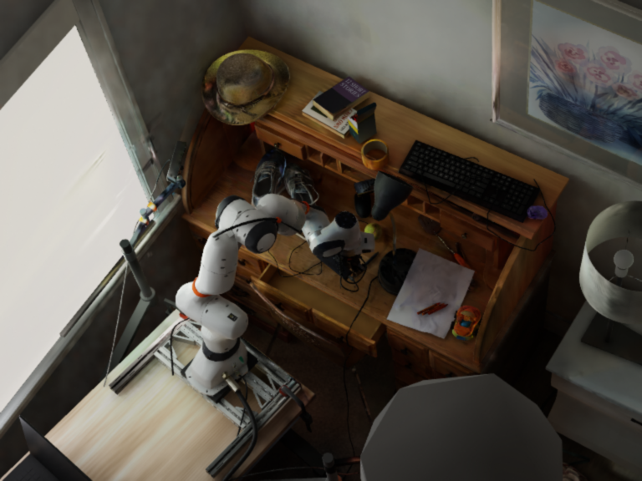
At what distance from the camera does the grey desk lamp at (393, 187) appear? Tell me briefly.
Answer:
Looks like 4.13 m.
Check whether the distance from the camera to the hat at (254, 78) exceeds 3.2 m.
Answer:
Yes
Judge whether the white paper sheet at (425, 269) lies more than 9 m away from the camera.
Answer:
No
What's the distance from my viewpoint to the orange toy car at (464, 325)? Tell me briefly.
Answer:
4.37 m, roughly.
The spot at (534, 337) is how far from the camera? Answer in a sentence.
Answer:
That's 5.01 m.
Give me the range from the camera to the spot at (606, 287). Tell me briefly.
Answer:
About 3.91 m from the camera.
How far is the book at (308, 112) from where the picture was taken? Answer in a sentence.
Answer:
The depth is 4.40 m.
